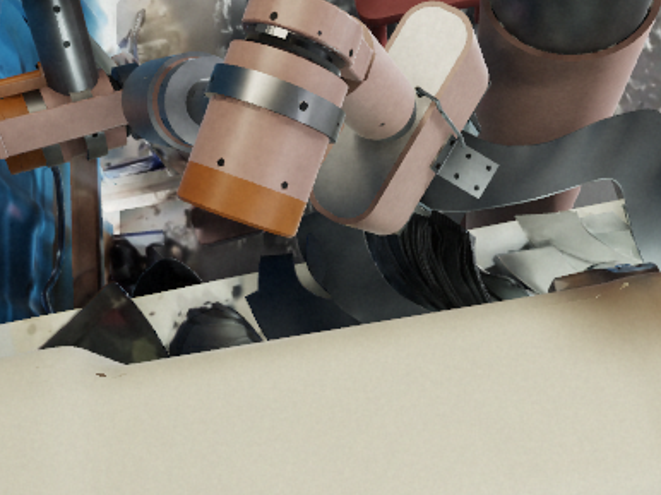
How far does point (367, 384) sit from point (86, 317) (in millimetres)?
539

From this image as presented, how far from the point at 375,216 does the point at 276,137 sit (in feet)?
0.546

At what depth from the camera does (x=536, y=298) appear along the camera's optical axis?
0.861 feet

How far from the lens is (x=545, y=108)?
746 millimetres

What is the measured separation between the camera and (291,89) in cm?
26.7

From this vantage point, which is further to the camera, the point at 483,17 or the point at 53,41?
the point at 483,17

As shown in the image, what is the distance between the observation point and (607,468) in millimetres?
234

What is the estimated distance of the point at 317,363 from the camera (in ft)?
0.858

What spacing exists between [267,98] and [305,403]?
11.7cm

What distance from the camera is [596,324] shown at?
0.819 ft

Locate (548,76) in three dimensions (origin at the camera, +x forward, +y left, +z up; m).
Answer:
(0.688, -0.221, 0.173)

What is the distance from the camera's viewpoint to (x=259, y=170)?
27.0 cm

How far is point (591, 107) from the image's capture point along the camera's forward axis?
746 millimetres

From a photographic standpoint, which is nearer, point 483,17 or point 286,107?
point 286,107

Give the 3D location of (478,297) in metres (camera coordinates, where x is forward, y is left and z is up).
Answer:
(0.582, -0.125, -0.042)

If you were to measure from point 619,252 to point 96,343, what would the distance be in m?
0.519

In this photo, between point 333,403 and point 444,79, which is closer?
point 333,403
